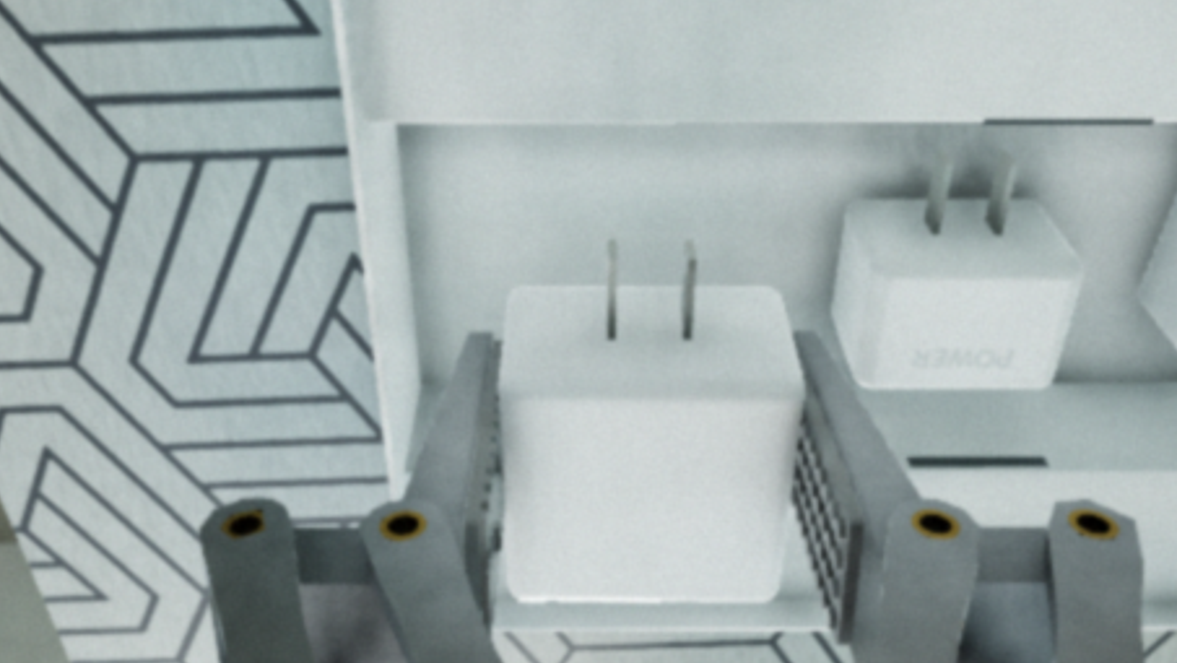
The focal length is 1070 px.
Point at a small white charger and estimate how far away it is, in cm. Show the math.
Position in the image: (970, 310)
Endpoints: (836, 269), (1083, 269)
Span in the image = 1083 − 836 = 247 px
Real span ≈ 4.8 cm
Distance from the camera = focal length × real span ÷ span in the image = 1070 × 4.8 ÷ 247 = 20.8 cm
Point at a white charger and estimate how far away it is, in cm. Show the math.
Position in the image: (645, 477)
Endpoints: (652, 286), (652, 600)
Span in the image = 600 − 286 = 314 px
Real span ≈ 5.6 cm
Distance from the camera = focal length × real span ÷ span in the image = 1070 × 5.6 ÷ 314 = 19.1 cm
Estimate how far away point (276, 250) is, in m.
0.240
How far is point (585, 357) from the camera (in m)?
0.174
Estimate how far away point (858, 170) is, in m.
0.227
